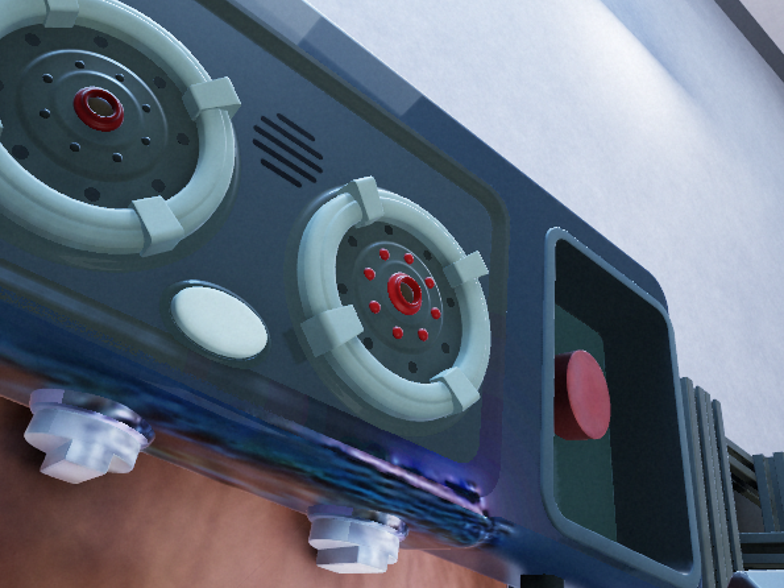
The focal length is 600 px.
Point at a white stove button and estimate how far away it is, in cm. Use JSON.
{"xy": [222, 310], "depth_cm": 16.5}
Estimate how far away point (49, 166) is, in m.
0.154
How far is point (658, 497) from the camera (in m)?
0.277
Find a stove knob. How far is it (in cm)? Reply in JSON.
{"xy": [343, 543], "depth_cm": 18.5}
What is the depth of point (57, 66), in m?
0.164
